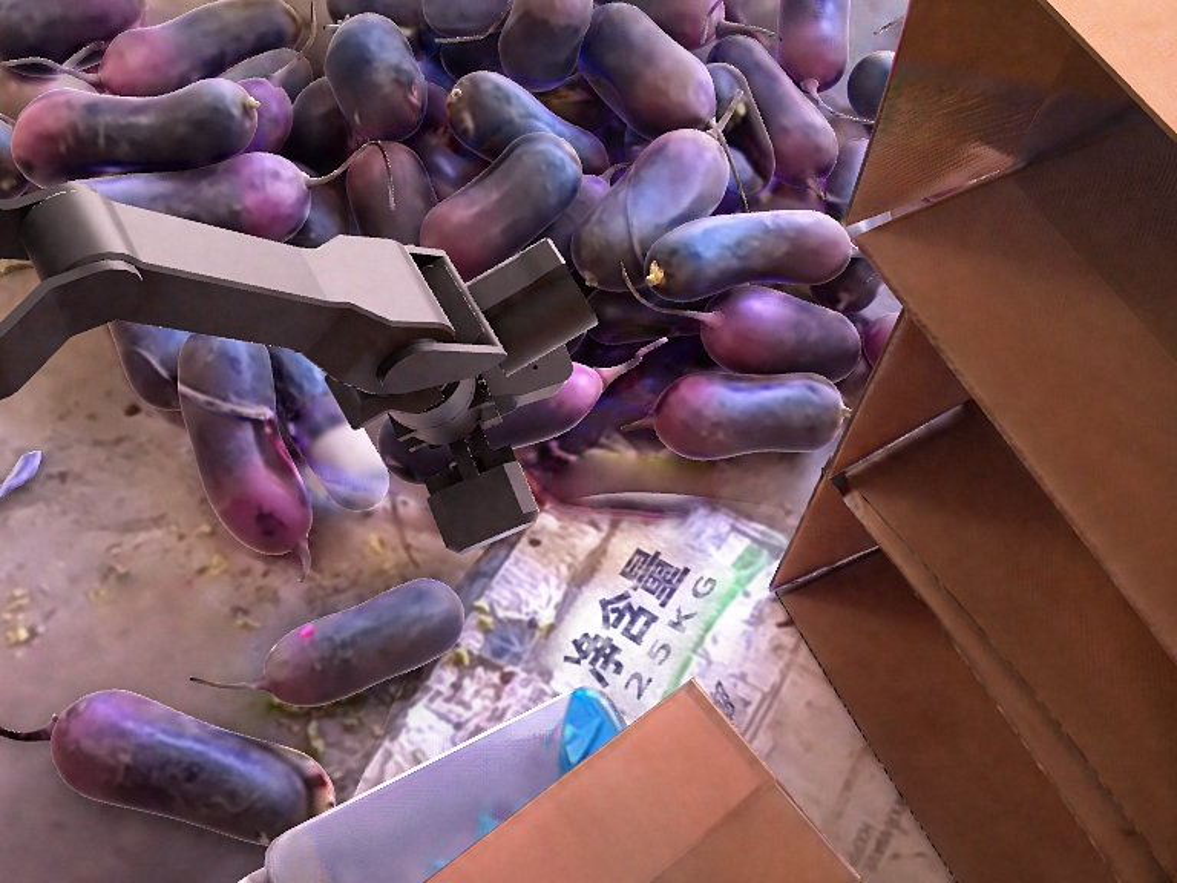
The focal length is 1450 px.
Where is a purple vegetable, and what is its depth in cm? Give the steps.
Position in the image: (131, 727)
Endpoints: (152, 813), (185, 714)
Apparent size = sqrt((185 - 152)^2 + (813 - 714)^2) = 104 px
Real size ≈ 6.3 cm
Depth = focal length * real size / apparent size = 1450 * 6.3 / 104 = 87.8 cm
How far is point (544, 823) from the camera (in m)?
0.681
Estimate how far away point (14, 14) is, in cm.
116.8
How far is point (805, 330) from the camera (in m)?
1.075
